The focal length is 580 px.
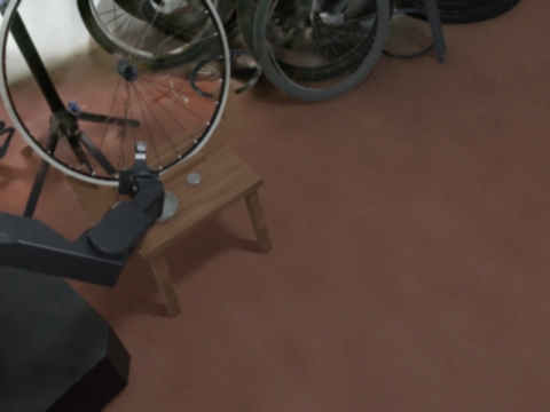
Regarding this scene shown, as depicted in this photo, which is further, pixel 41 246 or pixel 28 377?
pixel 28 377

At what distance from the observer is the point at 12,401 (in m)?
1.414

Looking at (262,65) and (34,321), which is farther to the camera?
(262,65)

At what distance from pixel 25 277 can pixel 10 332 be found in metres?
0.174

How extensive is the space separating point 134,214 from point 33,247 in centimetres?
22.9

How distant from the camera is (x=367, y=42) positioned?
2362mm

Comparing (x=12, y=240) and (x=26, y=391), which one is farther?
(x=26, y=391)

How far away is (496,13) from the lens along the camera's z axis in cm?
255.4

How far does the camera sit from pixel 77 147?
1.979 m

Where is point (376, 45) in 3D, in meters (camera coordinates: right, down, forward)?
(0.400, -0.638, 2.321)

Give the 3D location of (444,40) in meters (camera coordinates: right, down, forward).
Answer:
(0.694, -0.683, 2.431)

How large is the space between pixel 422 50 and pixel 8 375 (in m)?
1.966

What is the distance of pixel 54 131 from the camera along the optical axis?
1.881 m

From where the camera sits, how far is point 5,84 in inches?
54.94

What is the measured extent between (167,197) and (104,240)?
550mm

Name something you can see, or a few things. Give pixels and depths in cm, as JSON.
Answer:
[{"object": "small dark wheel", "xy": [194, 87], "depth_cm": 245.1}, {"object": "black bike repair stand", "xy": [62, 124], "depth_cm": 185.6}, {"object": "grey wheel", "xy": [260, 49], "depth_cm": 214.6}, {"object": "tyre", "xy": [480, 13], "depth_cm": 254.3}]

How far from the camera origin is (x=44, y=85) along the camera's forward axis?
1.759 m

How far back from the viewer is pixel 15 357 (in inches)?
58.54
